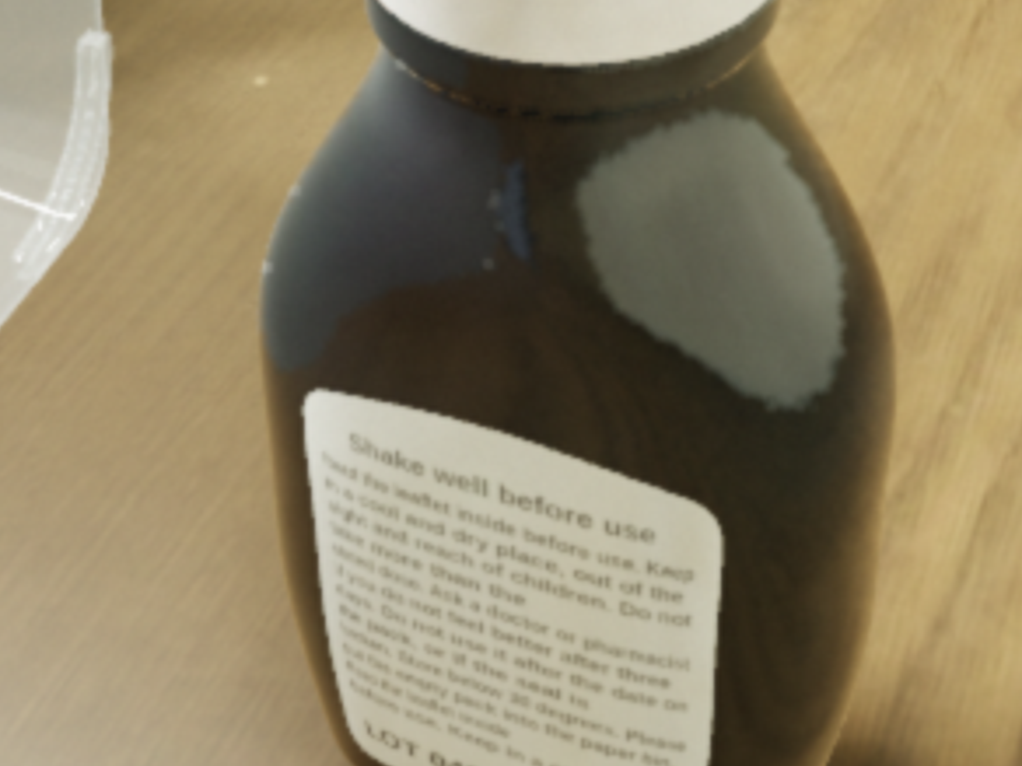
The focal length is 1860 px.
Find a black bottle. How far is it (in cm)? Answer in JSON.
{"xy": [687, 358], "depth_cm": 12.9}
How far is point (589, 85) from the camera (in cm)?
11.9
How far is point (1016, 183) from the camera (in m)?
0.254
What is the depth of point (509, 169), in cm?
12.5
